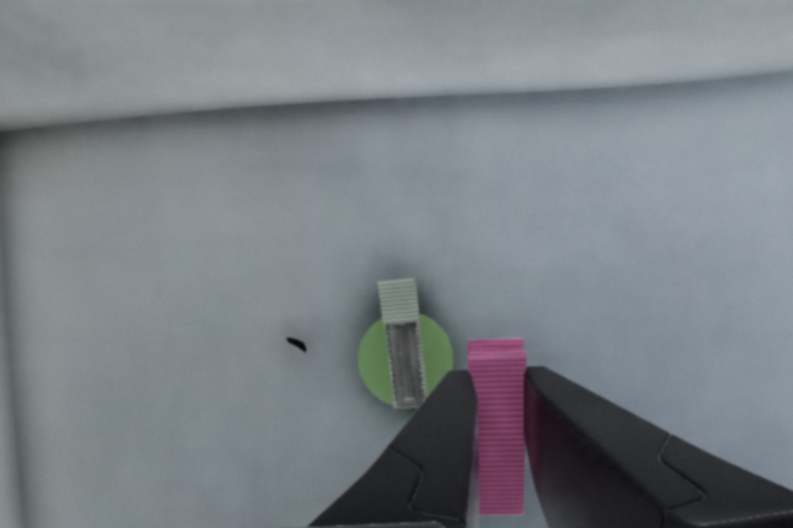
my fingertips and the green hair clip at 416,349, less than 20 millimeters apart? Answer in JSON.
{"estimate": false}
